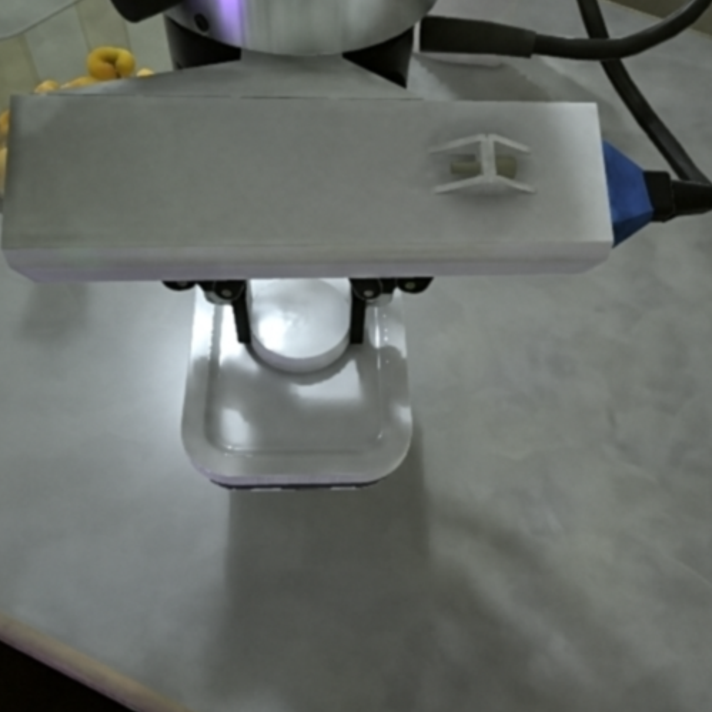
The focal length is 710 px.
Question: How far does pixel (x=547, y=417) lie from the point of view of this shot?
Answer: 455 millimeters

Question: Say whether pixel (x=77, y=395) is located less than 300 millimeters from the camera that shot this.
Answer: no

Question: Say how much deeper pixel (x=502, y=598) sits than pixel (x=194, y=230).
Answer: 234 millimeters

